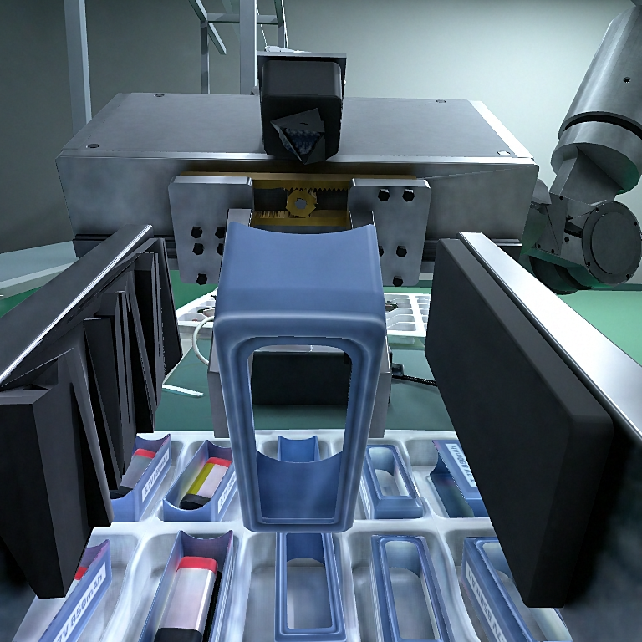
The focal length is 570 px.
- Report the depth value at point 252,271.
- 90 mm.
- How far back from the lens is the blue housing at 290,549?
- 284 mm.
- Point 288,374 vs point 486,191, which is nearer the lens?
- Point 486,191.
- What distance is the empty housing at 382,551 from the camera at?
- 262 mm.
